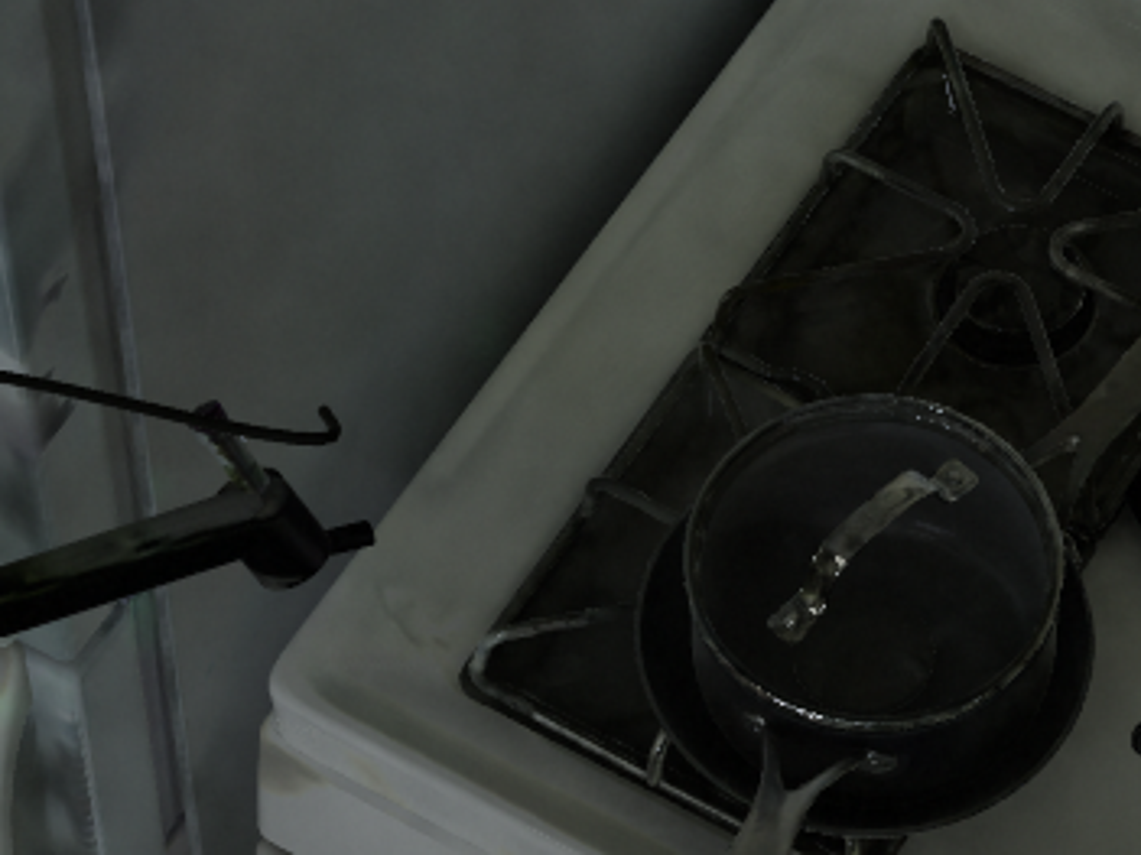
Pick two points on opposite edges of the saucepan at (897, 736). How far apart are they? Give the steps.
True span: about 13.3 cm
Edge pixels: (725, 736), (1023, 736)
Span in pixels = 1023 - 725 = 298 px
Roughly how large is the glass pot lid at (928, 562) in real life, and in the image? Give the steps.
True span: about 16.9 cm
Edge pixels: (682, 562), (1062, 562)
Span in pixels = 1062 - 682 = 380 px
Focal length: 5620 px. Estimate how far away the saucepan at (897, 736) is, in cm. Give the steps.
Depth = focal length * true span / span in pixels = 5620 * 13.3 / 298 = 250.8 cm
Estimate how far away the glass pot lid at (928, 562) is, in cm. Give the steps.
Depth = focal length * true span / span in pixels = 5620 * 16.9 / 380 = 249.9 cm
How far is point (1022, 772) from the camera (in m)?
2.516
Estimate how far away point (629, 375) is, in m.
2.717
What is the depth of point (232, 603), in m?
2.612
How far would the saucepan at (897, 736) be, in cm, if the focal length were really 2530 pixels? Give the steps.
Depth = focal length * true span / span in pixels = 2530 * 13.3 / 298 = 112.9 cm
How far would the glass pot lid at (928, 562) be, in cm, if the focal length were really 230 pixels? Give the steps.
Depth = focal length * true span / span in pixels = 230 * 16.9 / 380 = 10.2 cm
